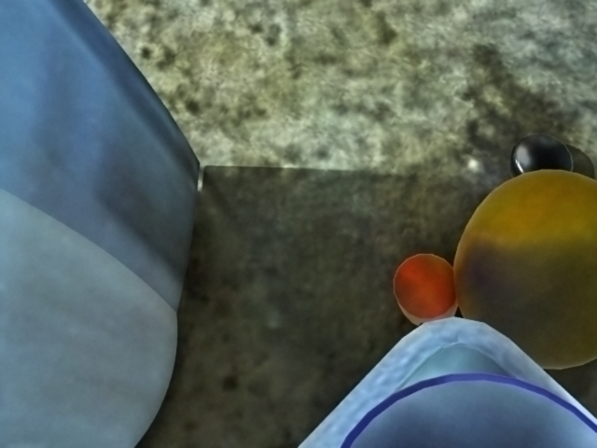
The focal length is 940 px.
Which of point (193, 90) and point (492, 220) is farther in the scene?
point (193, 90)

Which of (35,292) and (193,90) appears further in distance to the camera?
(193,90)

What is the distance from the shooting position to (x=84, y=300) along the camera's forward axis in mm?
271

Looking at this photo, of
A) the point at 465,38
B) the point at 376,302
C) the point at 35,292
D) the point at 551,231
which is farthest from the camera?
the point at 465,38

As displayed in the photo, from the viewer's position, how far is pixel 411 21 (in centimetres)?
41.7

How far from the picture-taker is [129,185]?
310 millimetres

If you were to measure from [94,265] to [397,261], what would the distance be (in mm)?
150

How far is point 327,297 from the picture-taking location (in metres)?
0.390

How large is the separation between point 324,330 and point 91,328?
129 mm

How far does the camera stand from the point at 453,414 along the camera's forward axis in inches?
7.97

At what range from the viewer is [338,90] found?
0.412 m

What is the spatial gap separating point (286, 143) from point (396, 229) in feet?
0.201

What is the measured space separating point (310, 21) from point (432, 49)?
56mm

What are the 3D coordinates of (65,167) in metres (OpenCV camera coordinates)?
(-0.063, -0.015, 0.252)

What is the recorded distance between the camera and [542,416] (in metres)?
0.201

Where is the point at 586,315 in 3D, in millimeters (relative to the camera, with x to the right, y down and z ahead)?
(99, 31, 322)

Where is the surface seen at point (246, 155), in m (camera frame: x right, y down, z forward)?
(-0.023, -0.030, 0.409)

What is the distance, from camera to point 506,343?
0.806ft

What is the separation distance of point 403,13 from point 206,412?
0.194m

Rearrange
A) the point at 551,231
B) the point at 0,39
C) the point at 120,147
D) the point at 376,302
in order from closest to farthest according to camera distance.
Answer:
the point at 0,39, the point at 120,147, the point at 551,231, the point at 376,302

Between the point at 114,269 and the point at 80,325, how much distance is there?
0.035 meters

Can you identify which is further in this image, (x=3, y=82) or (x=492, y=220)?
(x=492, y=220)

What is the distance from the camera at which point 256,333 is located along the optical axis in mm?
389
